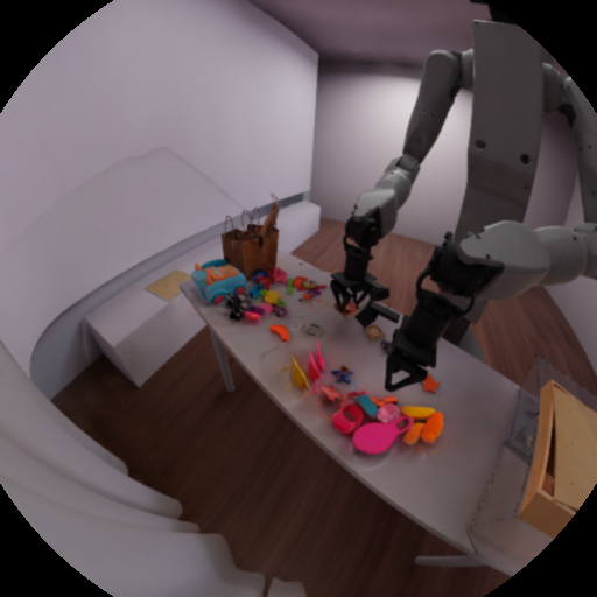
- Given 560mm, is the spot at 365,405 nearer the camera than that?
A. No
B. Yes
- B
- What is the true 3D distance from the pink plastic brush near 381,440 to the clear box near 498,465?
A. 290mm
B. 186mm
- A
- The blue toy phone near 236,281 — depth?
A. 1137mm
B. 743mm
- B
